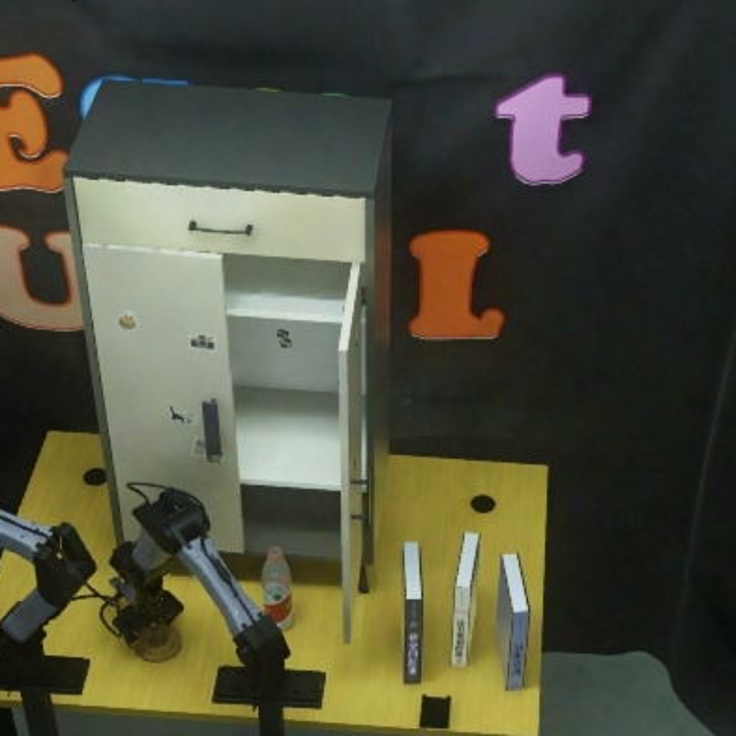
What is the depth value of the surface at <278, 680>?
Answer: About 3.17 m
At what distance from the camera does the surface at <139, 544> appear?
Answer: About 3.32 m
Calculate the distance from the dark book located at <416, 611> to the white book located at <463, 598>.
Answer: About 0.11 m
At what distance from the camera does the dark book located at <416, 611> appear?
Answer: About 3.33 m
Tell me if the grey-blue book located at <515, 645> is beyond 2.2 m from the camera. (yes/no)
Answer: Yes
